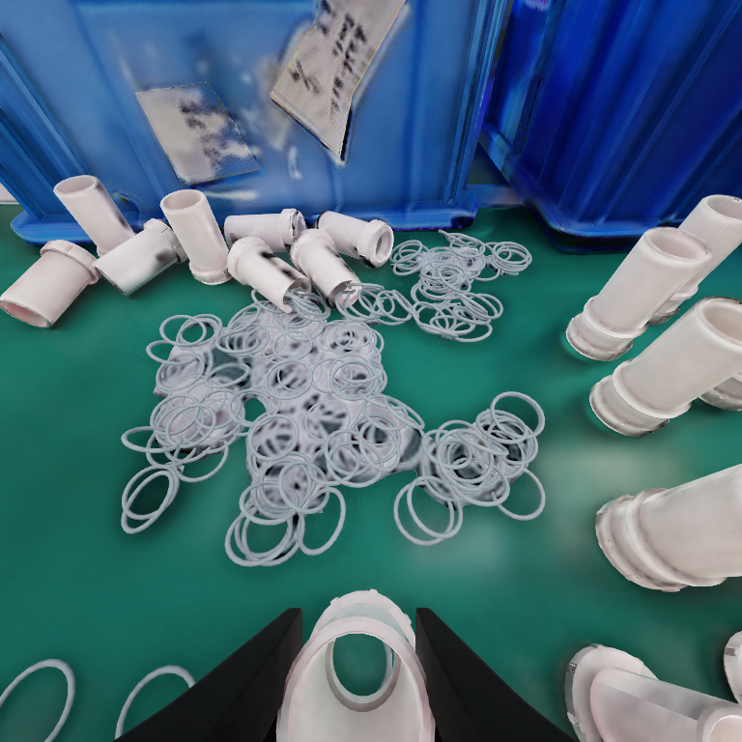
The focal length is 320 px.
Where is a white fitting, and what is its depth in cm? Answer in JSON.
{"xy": [64, 258], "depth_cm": 19.4}
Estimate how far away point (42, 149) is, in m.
0.202
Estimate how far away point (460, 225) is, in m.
0.247
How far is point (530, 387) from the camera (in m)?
0.167
